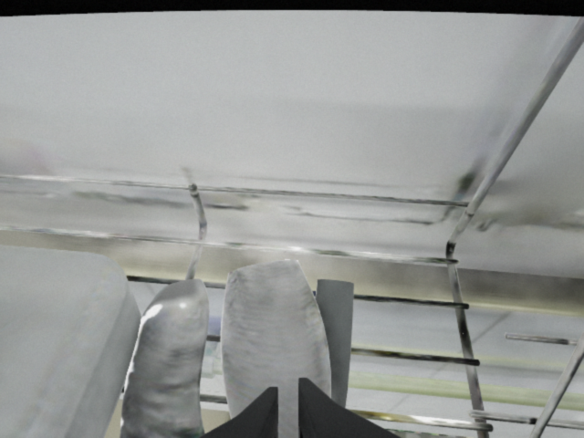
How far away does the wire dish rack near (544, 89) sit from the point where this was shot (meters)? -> Roughly 0.126 m from the viewpoint.
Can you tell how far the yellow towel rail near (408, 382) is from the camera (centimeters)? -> I'd estimate 31.4 cm.
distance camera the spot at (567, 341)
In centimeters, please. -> About 13.3 cm from the camera.
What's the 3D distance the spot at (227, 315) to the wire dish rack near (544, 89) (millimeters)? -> approx 149 mm
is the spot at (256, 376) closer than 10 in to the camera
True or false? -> True
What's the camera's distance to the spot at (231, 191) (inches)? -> Its depth is about 7.6 in.
